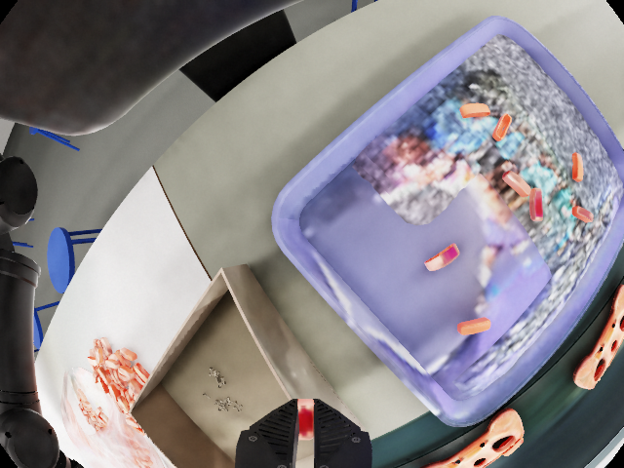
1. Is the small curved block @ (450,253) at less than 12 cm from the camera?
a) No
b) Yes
a) No
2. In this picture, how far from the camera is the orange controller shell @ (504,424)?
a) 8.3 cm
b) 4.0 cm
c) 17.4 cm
c) 17.4 cm
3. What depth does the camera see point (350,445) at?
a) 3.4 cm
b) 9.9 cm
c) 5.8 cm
b) 9.9 cm
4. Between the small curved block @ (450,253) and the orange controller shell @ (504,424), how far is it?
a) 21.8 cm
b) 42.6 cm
a) 21.8 cm
